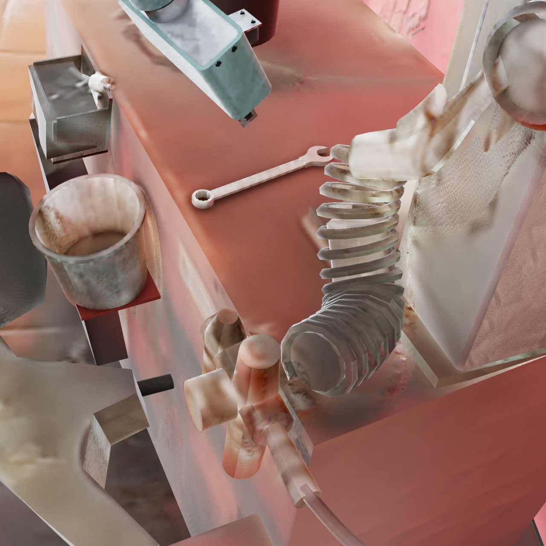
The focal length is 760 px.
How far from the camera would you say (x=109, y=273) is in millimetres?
827

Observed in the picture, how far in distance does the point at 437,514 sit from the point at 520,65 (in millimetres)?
550

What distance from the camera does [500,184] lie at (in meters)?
0.503

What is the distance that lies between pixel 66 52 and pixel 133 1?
1.788 feet

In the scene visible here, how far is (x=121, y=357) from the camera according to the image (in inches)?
46.60

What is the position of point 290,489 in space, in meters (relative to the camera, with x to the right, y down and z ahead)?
(0.012, 0.149, 0.526)

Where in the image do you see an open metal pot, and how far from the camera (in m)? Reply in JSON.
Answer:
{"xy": [100, 212], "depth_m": 0.900}

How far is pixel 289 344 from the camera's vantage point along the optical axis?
578 mm

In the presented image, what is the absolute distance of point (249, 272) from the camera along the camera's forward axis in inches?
27.08

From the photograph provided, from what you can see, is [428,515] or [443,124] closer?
[443,124]

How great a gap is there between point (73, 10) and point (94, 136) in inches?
8.69

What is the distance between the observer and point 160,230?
830 mm

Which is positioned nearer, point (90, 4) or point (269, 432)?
point (269, 432)

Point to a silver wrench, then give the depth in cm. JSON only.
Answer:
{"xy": [251, 181], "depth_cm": 76.9}

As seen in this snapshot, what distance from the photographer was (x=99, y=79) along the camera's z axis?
2.912 ft

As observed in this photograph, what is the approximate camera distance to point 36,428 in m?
0.799

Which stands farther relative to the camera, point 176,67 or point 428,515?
point 176,67

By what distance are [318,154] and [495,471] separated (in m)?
0.385

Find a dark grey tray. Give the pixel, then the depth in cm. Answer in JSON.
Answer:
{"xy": [68, 106], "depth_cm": 88.5}

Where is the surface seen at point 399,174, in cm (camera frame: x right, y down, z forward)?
(8.5, -6.7, 51.4)

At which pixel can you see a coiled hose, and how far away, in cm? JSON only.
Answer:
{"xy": [344, 325], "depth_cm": 55.5}

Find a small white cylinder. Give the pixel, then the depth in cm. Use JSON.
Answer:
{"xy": [97, 85], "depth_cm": 88.8}
